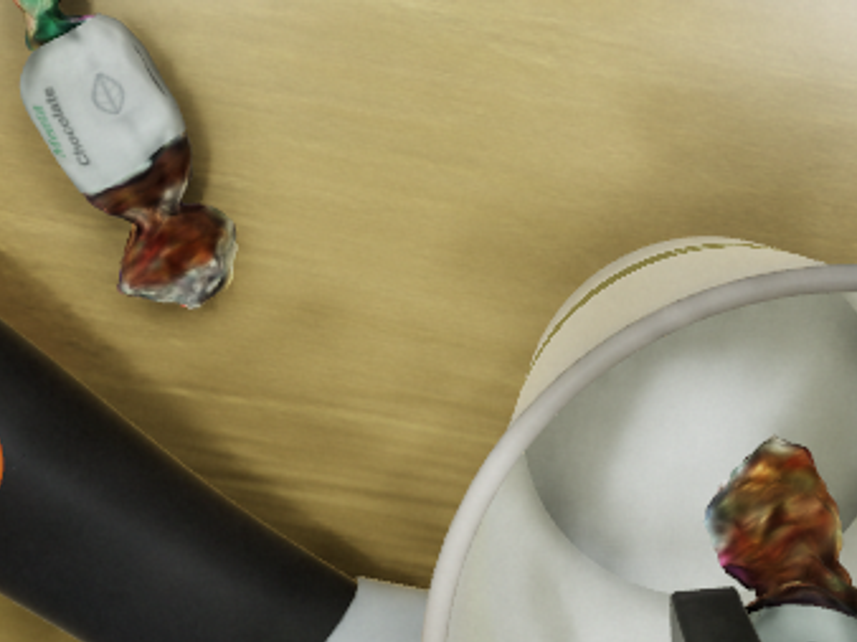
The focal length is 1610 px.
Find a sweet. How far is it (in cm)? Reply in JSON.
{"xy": [92, 95], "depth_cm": 23.9}
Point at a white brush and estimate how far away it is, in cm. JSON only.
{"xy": [13, 521], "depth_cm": 23.8}
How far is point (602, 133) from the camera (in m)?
0.257
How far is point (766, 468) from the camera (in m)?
0.180
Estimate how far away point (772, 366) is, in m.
0.262
